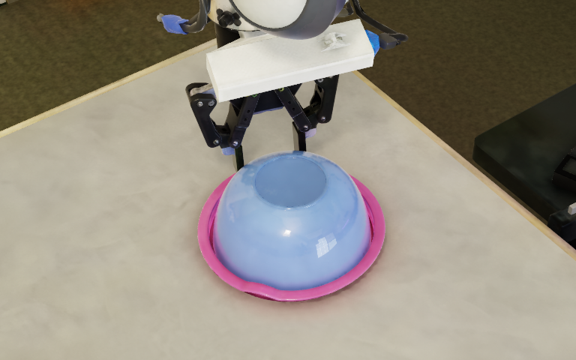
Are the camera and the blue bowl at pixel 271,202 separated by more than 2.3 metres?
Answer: No.
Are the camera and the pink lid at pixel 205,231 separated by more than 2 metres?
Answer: No.
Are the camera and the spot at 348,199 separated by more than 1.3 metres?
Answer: No.
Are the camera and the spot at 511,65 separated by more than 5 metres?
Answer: No.
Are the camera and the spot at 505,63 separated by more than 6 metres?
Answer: No.
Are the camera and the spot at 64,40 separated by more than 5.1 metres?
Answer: No.
